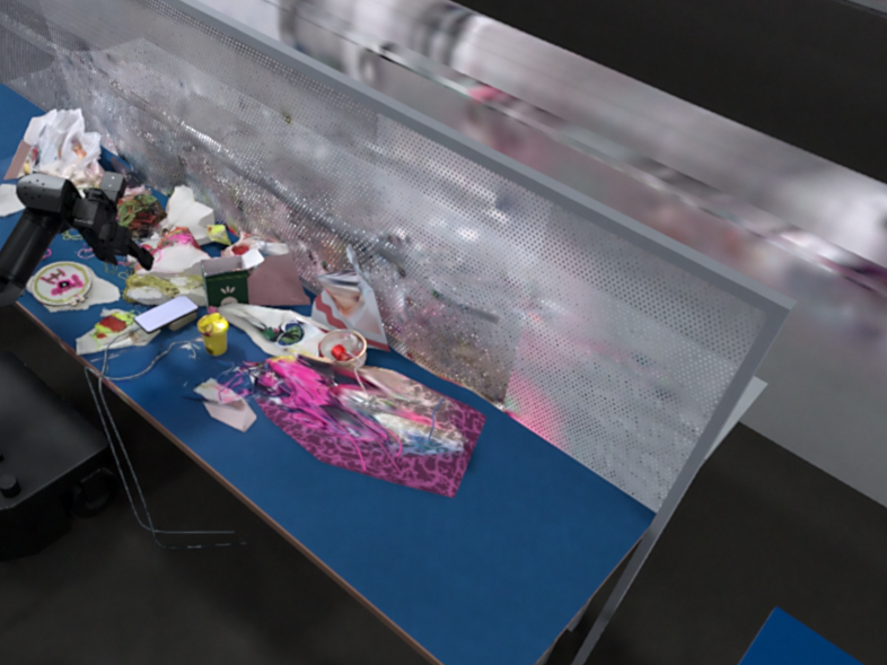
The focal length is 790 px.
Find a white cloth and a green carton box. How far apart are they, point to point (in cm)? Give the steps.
White cloth: at (175, 265), depth ≈ 210.9 cm
Green carton box: at (225, 277), depth ≈ 202.4 cm
Difference in the image plane ≈ 15.9 cm
Depth difference = 210.9 - 202.4 = 8.5 cm
Total distance = sqrt(difference in the image plane^2 + depth difference^2) = sqrt(15.9^2 + 8.5^2) = 18.0 cm
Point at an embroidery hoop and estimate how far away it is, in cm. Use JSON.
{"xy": [61, 283], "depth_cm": 212.1}
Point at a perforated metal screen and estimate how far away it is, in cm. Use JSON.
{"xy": [561, 193], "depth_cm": 144.4}
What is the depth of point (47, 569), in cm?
241.6
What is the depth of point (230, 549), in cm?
250.8
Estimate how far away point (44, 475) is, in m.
2.28
